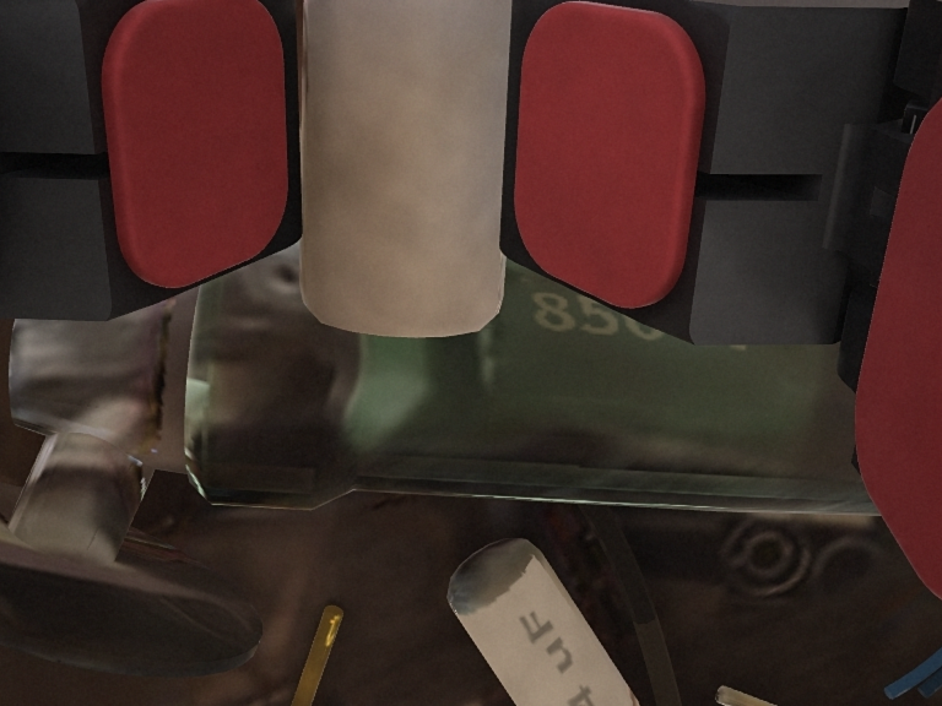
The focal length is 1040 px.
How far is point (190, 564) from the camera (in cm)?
26.2
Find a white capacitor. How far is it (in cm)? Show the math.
Position in the image: (497, 587)
Edge pixels: (493, 671), (580, 612)
Apparent span = √((580 - 493)² + (671 - 612)²) = 105 px
True span ≈ 2.8 cm
Distance = focal length · true span / apparent span = 1040 · 2.8 / 105 = 27.7 cm
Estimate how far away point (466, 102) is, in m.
0.144
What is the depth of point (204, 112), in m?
0.126
